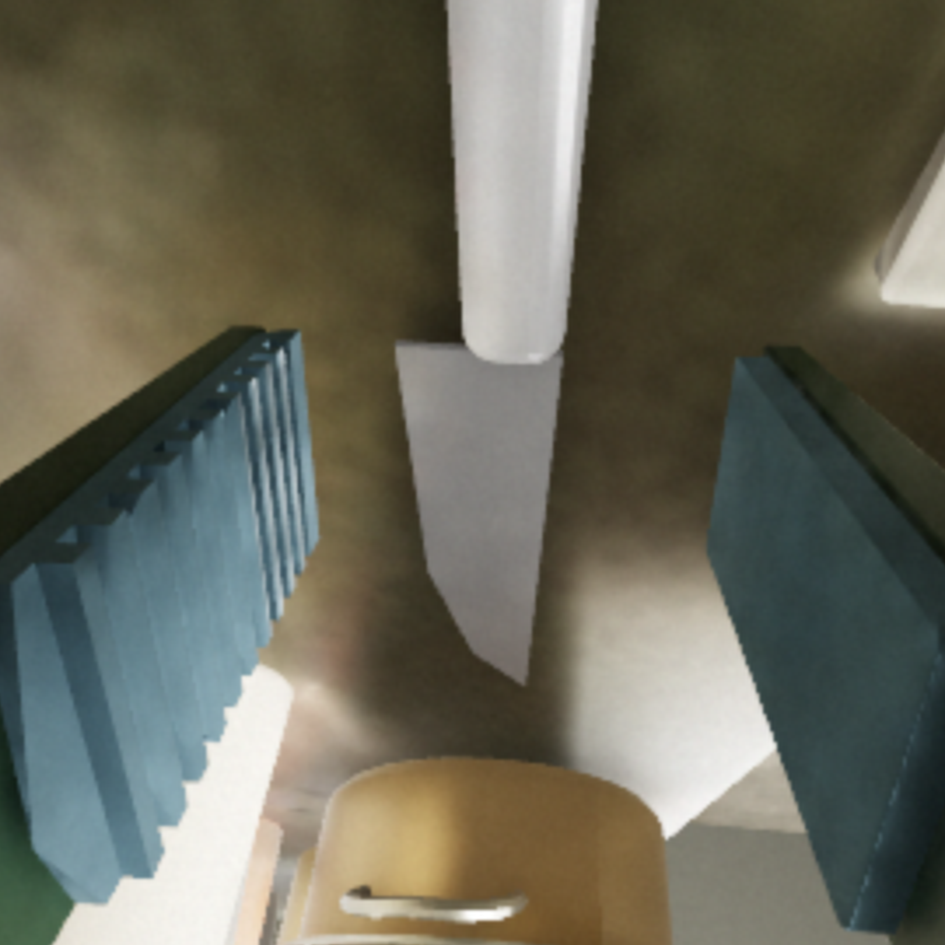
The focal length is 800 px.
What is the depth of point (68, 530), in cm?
4.4
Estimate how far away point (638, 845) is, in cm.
39.7
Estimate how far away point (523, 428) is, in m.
0.181
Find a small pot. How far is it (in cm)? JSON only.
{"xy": [386, 873], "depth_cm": 36.9}
